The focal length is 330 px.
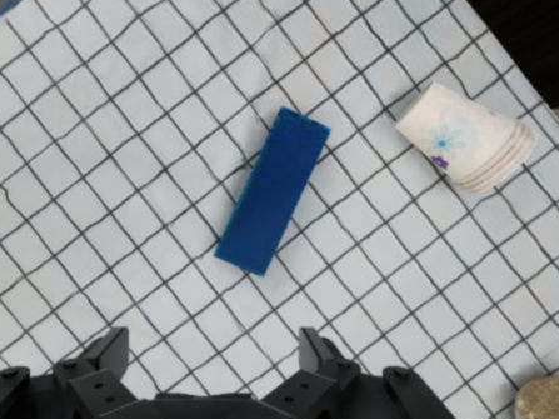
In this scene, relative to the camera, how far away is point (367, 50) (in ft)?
1.220

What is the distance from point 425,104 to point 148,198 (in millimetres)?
282

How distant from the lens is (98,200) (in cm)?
33.1

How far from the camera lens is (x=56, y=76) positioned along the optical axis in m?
0.322

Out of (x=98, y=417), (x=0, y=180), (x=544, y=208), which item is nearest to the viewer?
(x=98, y=417)

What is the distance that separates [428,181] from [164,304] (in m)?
0.309

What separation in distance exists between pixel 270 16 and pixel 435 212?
270 mm

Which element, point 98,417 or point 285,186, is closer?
point 98,417

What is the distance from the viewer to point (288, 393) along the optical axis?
0.097 metres

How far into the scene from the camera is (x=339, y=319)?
36.9cm

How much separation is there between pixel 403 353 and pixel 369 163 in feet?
0.678

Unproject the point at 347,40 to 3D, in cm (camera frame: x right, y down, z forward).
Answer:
(6.9, -17.8, 36.9)

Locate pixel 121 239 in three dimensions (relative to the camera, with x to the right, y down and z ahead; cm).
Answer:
(-16.8, 3.2, 33.6)

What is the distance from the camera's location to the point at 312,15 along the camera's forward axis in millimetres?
364

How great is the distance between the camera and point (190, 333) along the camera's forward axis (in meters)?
0.340

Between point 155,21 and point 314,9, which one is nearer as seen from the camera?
point 155,21

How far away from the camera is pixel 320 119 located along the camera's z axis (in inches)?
14.39
